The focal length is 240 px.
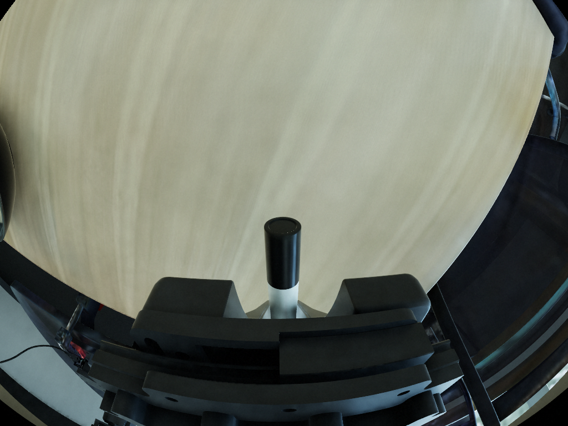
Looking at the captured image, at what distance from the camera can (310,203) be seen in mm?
196

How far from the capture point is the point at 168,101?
15.1cm

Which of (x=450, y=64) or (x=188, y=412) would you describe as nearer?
(x=188, y=412)

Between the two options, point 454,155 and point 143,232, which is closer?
point 454,155

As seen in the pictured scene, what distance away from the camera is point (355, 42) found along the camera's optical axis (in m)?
0.133

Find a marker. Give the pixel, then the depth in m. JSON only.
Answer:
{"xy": [280, 310], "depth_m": 0.131}

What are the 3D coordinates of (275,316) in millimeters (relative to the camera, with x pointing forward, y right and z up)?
(136, -5, -64)

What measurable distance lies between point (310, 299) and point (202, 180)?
17.2 cm

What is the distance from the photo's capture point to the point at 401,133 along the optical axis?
0.545ft

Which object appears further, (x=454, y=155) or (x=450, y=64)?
(x=454, y=155)

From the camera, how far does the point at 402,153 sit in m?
0.174

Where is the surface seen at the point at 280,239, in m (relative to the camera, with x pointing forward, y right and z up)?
(0.107, -0.002, -0.012)

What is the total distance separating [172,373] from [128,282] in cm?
27.8

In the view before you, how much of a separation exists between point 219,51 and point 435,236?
26.3 cm

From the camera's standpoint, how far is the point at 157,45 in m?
0.128

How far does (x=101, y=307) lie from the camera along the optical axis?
1.149 ft

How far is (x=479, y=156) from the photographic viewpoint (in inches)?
6.80

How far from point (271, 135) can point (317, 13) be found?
0.099 m
